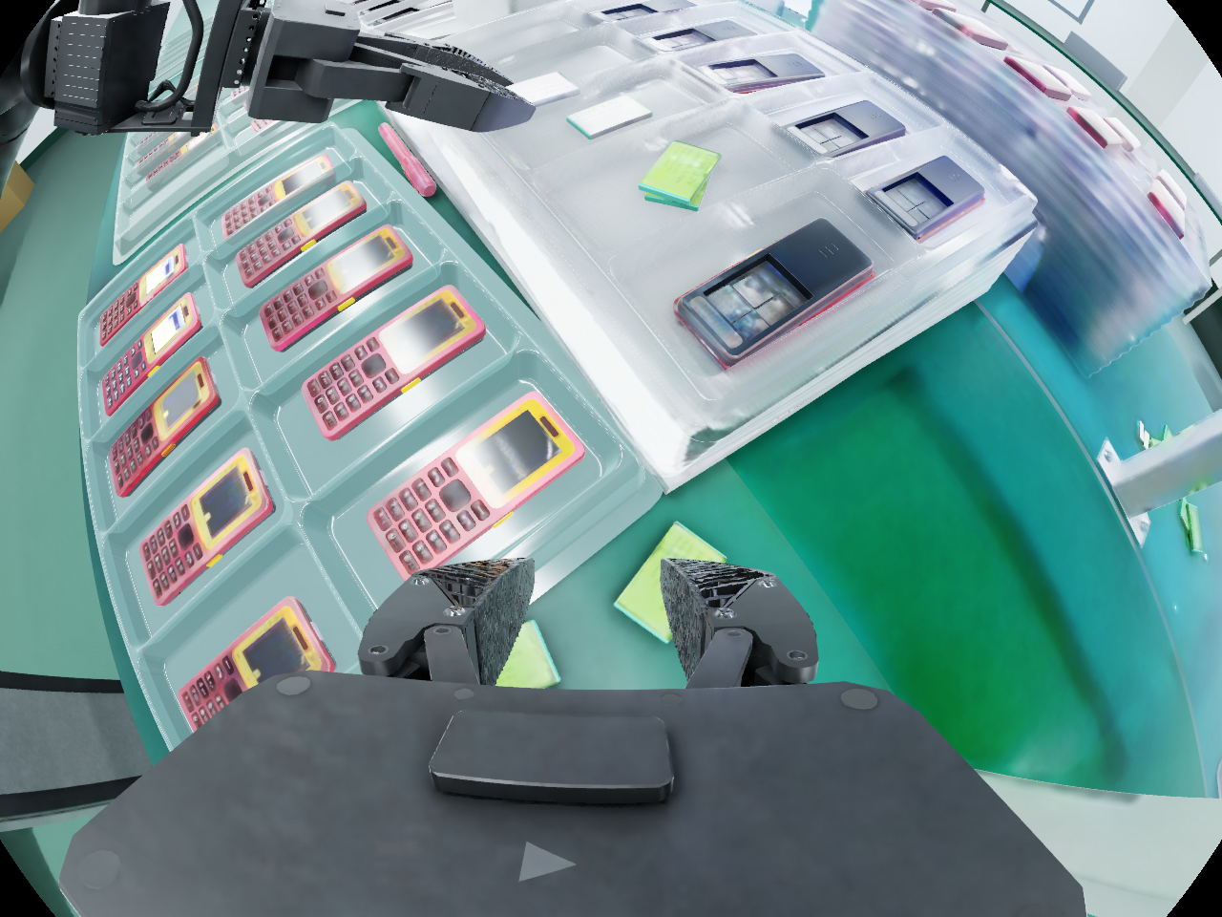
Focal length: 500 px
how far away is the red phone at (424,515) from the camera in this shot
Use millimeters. 245 mm
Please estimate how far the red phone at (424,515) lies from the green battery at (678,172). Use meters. 0.254 m
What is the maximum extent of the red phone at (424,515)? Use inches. 4.7 in
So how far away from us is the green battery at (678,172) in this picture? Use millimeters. 275 mm
